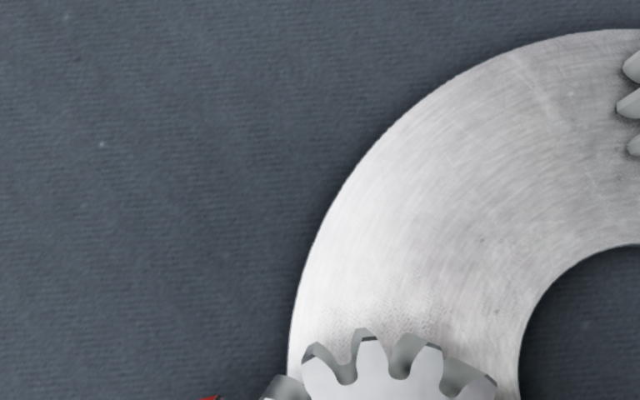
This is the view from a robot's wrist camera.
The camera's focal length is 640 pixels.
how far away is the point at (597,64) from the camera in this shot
The point at (597,64) has a depth from the camera of 12.7 cm.
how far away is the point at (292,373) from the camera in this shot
The point at (292,373) has a depth from the camera of 12.0 cm.
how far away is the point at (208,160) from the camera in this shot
The point at (208,160) has a depth from the camera of 13.4 cm.
